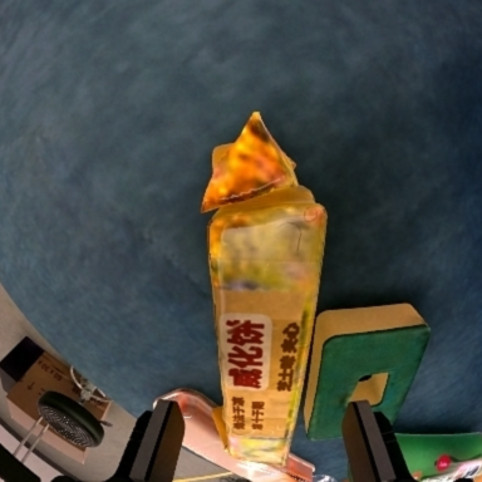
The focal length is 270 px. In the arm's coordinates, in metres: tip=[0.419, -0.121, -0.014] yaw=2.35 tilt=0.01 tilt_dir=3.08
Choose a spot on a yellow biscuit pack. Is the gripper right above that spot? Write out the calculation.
Yellow biscuit pack: at (280, 214)
Going straight down, the gripper lands at: (263, 392)
Gap right in the picture ≈ 0.006 m
Gap up in the picture ≈ 0.077 m
Picture right, in the arm's axes = (cos(yaw), sin(yaw)) = (cos(2.35), sin(2.35)) = (-0.703, 0.711)
Picture up, in the arm's axes = (-sin(yaw), cos(yaw)) = (-0.711, -0.703)
Move = gap right × picture right + gap up × picture up = 0.006 × (-0.703, 0.711) + 0.077 × (-0.711, -0.703) = (-0.059, -0.050) m
Goal = tip + move = (0.419, -0.121) + (-0.059, -0.050) = (0.360, -0.171) m
Length of the move = √((-0.059)² + (-0.050)²) = 0.077 m
Lined up (within 0.02 m)? 0.077 ≥ 0.02, so no
